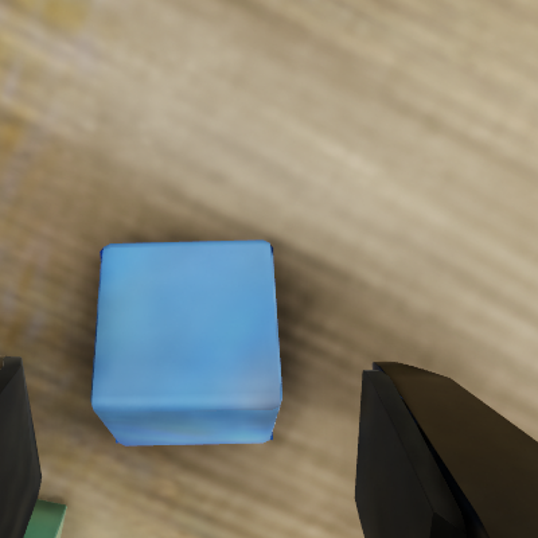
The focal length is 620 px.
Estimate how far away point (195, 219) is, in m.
0.108
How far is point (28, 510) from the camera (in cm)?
9.4
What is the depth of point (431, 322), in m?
0.114
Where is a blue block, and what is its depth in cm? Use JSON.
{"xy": [190, 353], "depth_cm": 9.8}
